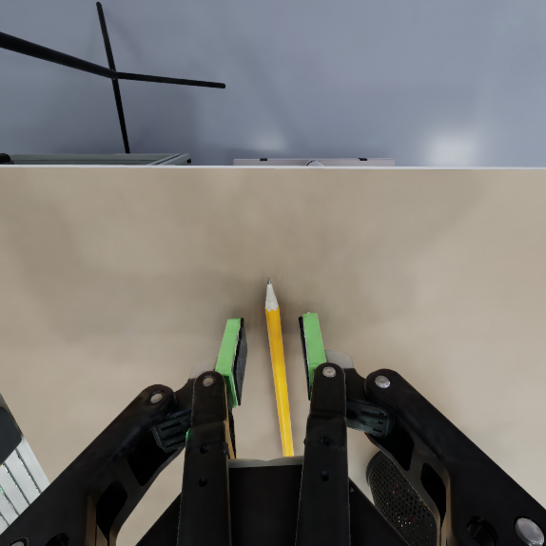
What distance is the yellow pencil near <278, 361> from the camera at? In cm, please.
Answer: About 17.3 centimeters from the camera.
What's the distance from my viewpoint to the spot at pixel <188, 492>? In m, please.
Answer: Its depth is about 0.078 meters.
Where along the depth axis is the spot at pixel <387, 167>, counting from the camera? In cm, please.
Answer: Its depth is about 14.1 centimeters.
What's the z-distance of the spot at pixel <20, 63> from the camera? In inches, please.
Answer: Depth: 33.5 inches.
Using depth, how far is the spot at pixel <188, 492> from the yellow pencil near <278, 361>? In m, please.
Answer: ~0.098 meters
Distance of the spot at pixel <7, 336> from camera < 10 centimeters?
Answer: No.
